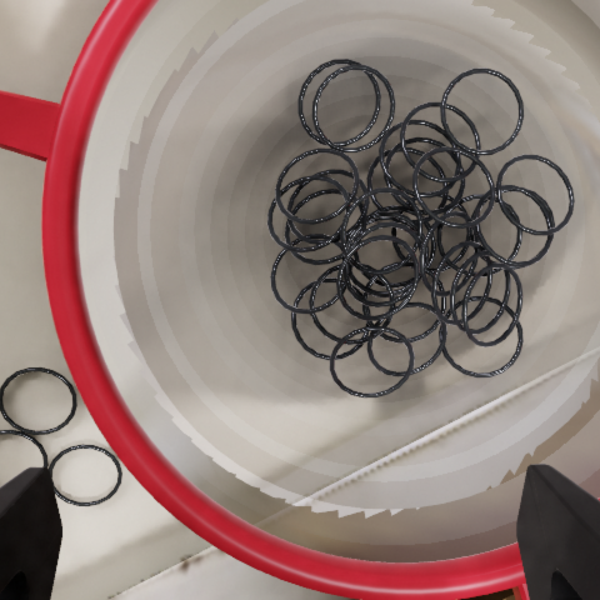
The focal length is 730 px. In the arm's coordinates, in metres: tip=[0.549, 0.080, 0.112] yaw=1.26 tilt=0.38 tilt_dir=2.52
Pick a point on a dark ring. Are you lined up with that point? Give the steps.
Dark ring: pixel (543, 253)
Spot straight below the gripper: (259, 395)
Error right in the image ≈ 0.063 m
Error up in the image ≈ 0.031 m
Image right, in the arm's axes = (cos(yaw), sin(yaw)) = (cos(1.26), sin(1.26)) = (0.306, 0.952)
Image up, in the arm's axes = (-sin(yaw), cos(yaw)) = (-0.952, 0.306)
Move = error right × image right + error up × image up = 0.063 × (0.306, 0.952) + 0.031 × (-0.952, 0.306) = (-0.010, 0.069) m
New position = tip + move = (0.549, 0.080) + (-0.010, 0.069) = (0.539, 0.149) m
Distance to move = √((-0.010)² + 0.069²) = 0.070 m
Lined up (within 0.02 m)? 0.070 ≥ 0.02, so no
